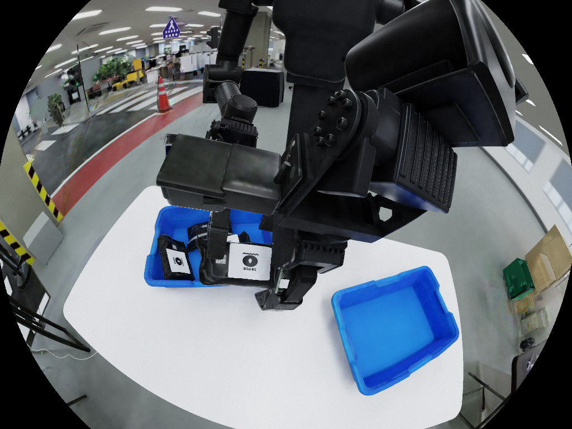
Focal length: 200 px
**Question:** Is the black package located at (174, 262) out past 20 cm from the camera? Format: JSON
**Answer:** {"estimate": true}

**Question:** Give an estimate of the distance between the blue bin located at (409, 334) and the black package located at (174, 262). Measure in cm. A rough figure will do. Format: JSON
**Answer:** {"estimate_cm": 61}

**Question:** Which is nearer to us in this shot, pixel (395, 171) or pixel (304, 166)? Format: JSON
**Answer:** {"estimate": "pixel (395, 171)"}

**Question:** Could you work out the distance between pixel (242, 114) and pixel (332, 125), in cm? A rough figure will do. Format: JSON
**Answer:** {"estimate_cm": 38}

